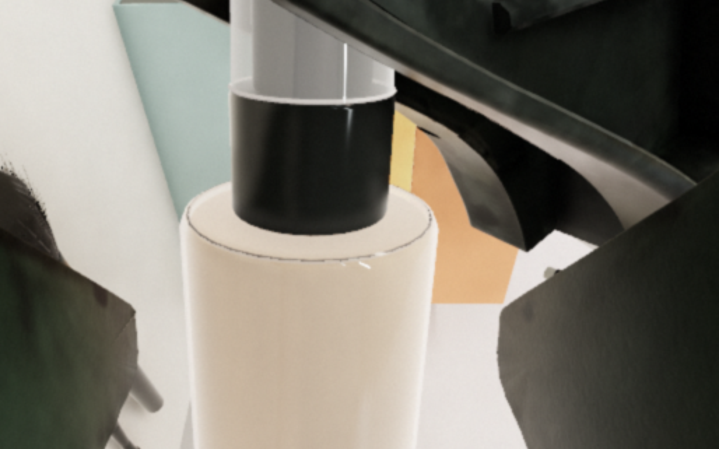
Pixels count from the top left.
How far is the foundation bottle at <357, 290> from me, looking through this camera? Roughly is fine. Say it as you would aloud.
Seven centimetres.

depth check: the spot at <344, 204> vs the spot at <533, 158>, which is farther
The spot at <533, 158>.

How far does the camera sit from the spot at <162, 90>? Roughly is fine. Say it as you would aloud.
Thirty centimetres.

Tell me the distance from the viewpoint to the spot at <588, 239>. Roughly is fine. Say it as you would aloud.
Fifteen centimetres.

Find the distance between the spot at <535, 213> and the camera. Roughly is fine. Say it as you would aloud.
Fifteen centimetres.

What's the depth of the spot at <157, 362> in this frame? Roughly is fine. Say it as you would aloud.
Thirty-four centimetres.

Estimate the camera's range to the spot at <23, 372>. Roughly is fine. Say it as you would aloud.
Six centimetres.

